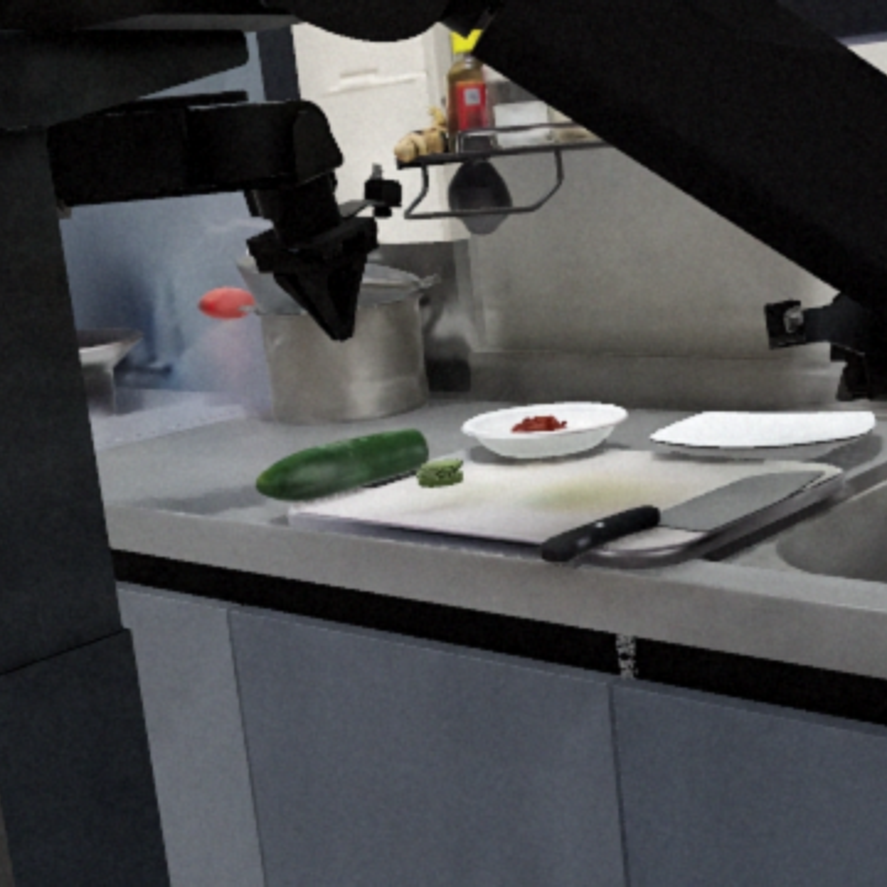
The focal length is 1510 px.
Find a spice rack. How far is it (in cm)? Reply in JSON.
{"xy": [489, 205], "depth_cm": 155.8}
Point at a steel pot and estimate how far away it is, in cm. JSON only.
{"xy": [392, 358], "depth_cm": 165.9}
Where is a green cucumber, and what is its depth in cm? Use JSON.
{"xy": [346, 459], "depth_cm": 123.3}
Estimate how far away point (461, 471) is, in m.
1.251
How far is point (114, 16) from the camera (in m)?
0.630
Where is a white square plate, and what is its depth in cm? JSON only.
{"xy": [787, 434], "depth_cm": 135.5}
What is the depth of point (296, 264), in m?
1.260
